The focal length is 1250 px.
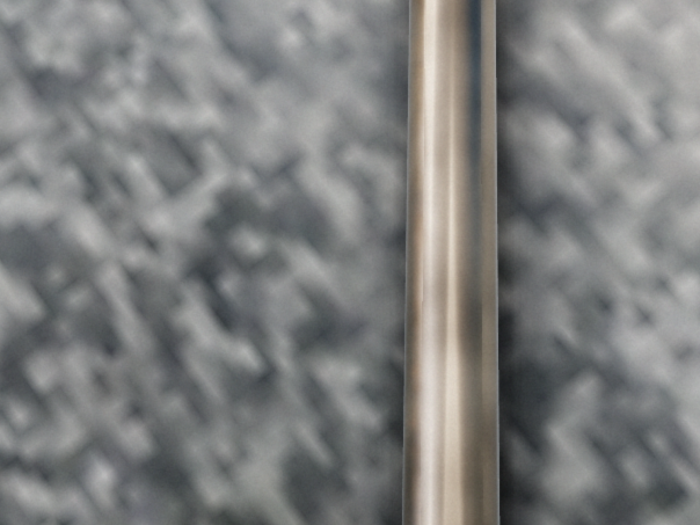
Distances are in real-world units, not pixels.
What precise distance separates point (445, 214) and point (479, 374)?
0.050 feet

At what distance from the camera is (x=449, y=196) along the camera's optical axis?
0.117 metres

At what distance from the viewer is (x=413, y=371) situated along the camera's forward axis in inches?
4.51

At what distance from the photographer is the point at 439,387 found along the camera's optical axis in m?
0.112

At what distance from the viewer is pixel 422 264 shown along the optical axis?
0.116 meters

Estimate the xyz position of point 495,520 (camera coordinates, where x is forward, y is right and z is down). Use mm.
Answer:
(111, 13, 23)

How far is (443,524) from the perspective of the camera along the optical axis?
0.109 meters

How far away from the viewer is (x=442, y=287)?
0.376 feet

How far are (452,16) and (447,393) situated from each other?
1.47 inches

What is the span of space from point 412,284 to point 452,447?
0.016 meters

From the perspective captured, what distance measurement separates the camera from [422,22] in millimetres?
123

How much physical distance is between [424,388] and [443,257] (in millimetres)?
12

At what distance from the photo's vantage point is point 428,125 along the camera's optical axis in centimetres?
12.0

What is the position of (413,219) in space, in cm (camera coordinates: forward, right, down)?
(11.9, 0.6, -0.4)
